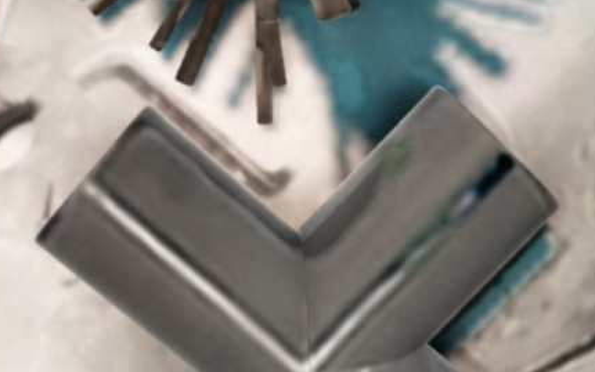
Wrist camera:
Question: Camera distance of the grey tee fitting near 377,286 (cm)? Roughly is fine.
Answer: about 13 centimetres

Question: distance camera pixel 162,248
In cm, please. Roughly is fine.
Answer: about 13 centimetres

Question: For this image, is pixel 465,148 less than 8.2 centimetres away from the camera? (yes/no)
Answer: no

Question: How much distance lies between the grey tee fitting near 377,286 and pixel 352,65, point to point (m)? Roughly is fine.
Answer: about 0.04 metres

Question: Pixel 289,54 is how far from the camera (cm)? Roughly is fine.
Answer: about 15 centimetres

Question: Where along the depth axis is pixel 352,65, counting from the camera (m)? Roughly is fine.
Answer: about 0.16 metres

